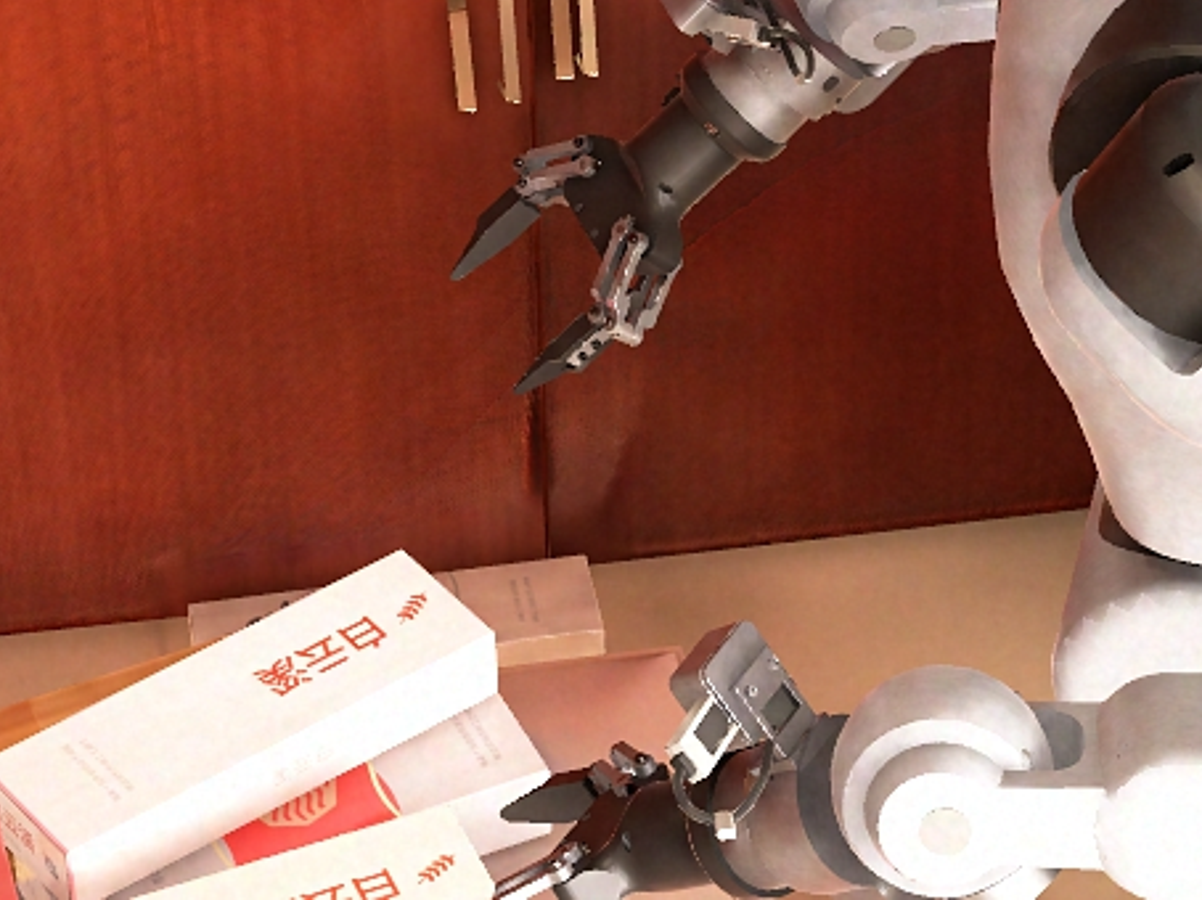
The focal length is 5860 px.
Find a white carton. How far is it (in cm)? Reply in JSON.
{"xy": [189, 718], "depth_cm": 319.1}
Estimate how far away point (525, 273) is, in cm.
390.2
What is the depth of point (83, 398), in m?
3.92
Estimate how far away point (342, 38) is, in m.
3.76
